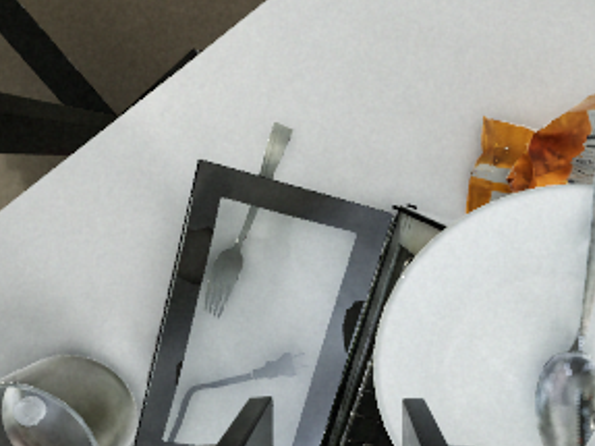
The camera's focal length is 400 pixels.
measured depth of the surface at (117, 48) = 117.3cm.
depth of the saucepan at (86, 417) = 37.5cm.
the surface at (577, 393)/the surface at (133, 152) closer to camera = The surface at (577, 393).
which farther the surface at (162, 36) or the silver utensil at (564, 417) = The surface at (162, 36).
more distant: the surface at (154, 202) or the surface at (523, 235) = The surface at (154, 202).
the surface at (508, 254) camera distance = 17.6cm.
3D dist the silver utensil at (564, 417) to the surface at (133, 152) = 40.4cm.
